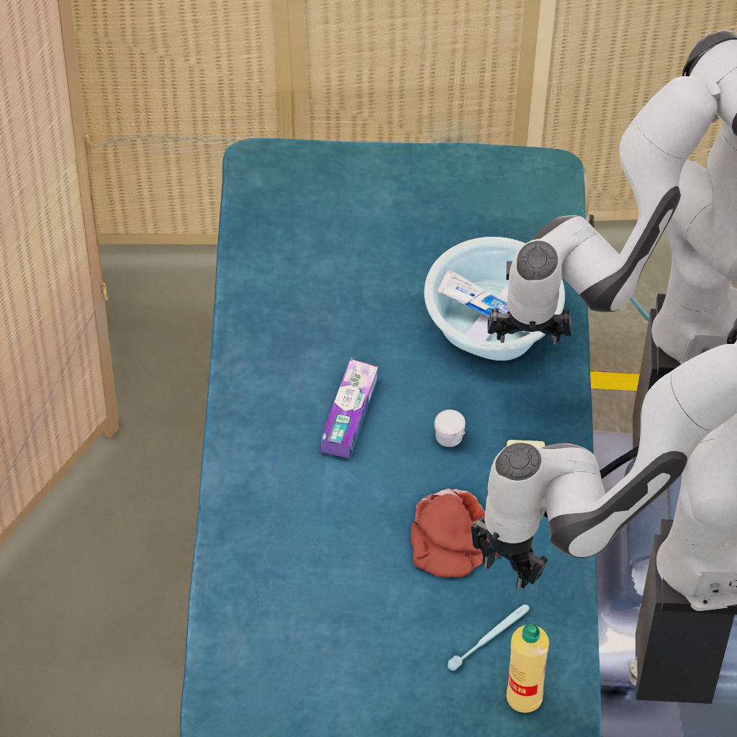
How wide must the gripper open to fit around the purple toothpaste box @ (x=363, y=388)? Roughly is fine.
Somewhere near 6cm.
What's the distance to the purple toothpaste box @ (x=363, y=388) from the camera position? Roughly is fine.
I'd say 455cm.
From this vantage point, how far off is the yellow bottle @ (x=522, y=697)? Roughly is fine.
417cm or so.
